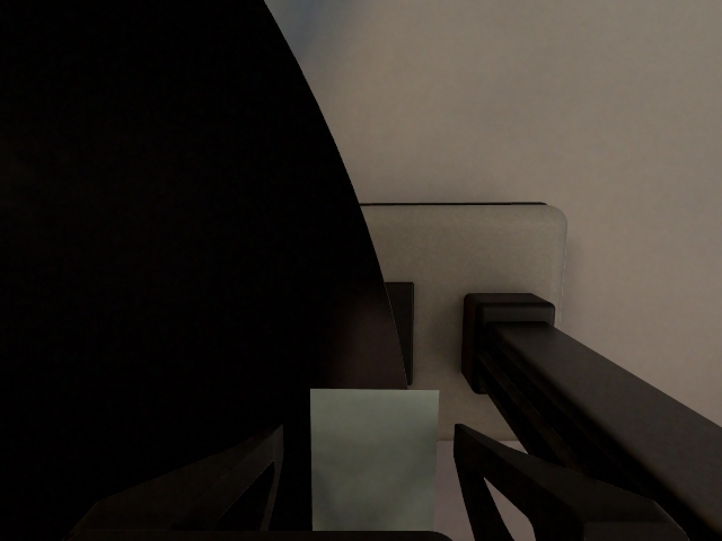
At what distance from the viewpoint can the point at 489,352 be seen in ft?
1.862

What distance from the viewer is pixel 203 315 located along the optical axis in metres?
0.138

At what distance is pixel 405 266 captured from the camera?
65.3 centimetres

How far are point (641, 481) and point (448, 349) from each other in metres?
0.432

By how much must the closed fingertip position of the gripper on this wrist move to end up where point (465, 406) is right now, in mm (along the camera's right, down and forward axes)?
(198, 196, 553)

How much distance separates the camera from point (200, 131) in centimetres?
12.7

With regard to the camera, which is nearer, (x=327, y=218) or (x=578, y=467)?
(x=327, y=218)

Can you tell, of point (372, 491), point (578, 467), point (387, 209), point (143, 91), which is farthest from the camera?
point (387, 209)

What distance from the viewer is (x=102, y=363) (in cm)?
14.1

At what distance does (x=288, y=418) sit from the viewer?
144mm

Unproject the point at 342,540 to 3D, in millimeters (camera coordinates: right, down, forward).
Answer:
(-3, 47, 62)

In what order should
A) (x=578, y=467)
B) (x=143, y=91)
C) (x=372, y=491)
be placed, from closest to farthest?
(x=143, y=91)
(x=372, y=491)
(x=578, y=467)

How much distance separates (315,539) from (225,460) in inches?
1.73

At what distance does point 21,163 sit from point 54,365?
0.077 metres

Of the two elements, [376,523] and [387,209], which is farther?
[387,209]

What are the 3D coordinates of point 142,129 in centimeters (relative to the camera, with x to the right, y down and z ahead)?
(-7.7, -5.0, 12.7)

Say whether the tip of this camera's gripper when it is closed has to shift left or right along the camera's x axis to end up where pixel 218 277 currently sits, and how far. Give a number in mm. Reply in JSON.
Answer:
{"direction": "left", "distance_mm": 57}

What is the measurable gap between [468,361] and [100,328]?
58.2cm

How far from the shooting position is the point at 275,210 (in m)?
0.131

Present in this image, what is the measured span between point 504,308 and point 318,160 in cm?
52.2

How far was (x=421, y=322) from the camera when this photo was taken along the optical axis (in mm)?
670

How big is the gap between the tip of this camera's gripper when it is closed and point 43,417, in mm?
131

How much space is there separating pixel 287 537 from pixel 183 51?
144mm

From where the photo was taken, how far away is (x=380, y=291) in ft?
0.446

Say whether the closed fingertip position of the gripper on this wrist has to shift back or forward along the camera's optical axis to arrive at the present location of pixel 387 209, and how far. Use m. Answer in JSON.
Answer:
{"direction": "forward", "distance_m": 0.513}

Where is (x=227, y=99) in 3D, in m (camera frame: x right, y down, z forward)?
(-0.047, -0.060, 0.125)

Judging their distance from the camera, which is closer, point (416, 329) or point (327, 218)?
point (327, 218)
